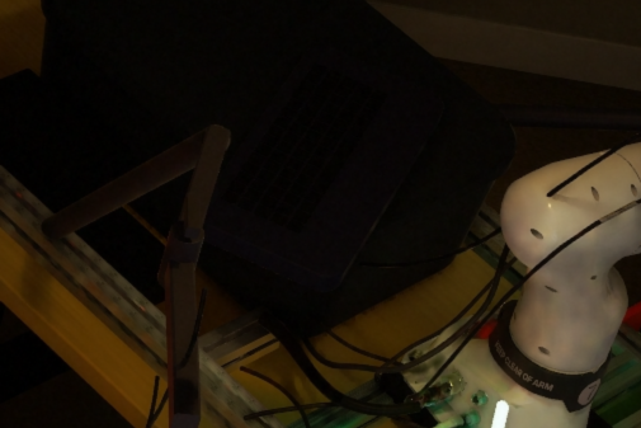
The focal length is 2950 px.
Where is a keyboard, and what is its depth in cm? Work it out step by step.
Pixel: (314, 188)
Endpoints: (253, 126), (386, 208)
Span in pixels = √((386 - 253)² + (208 - 126)²) = 156 px
Actual span ≈ 17.6 cm
Distance from the camera = focal length · actual span / span in pixels = 2950 · 17.6 / 156 = 332.8 cm
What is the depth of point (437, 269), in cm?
343.9
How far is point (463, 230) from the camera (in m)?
3.408
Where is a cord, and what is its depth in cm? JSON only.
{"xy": [389, 410], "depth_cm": 314.5}
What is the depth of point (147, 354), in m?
3.215
